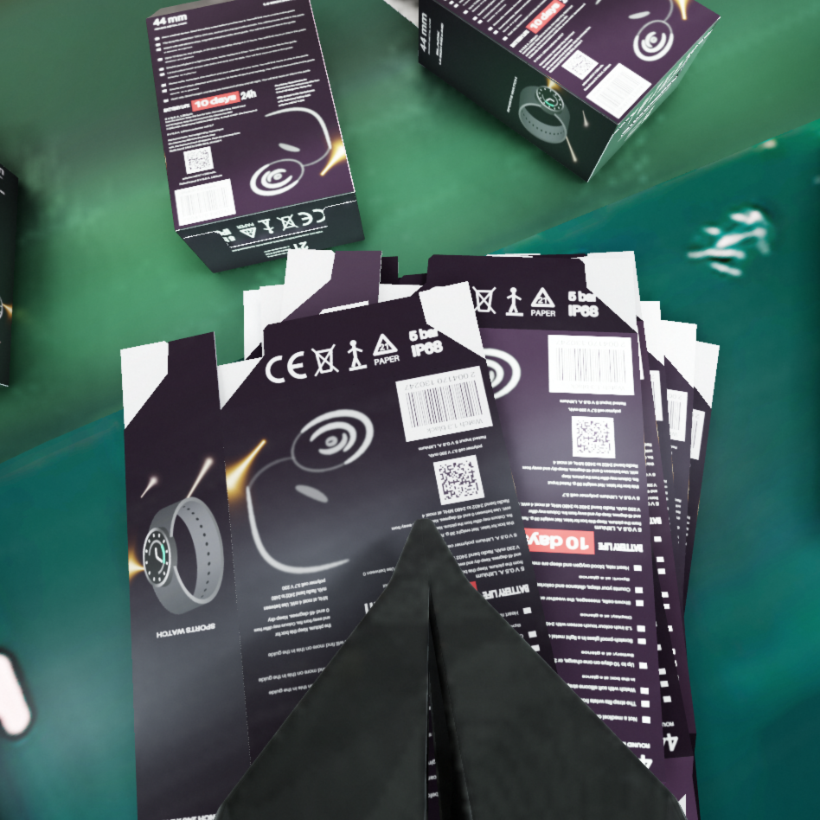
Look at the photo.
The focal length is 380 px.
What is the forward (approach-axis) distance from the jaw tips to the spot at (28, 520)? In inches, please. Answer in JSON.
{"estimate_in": 2}
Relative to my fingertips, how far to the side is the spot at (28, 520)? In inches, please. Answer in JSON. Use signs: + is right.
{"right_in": -7}
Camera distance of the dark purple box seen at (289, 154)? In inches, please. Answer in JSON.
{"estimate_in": 8}
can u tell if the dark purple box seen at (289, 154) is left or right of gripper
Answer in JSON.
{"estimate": "left"}
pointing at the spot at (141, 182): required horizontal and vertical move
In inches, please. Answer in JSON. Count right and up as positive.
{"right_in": -7, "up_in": 4}
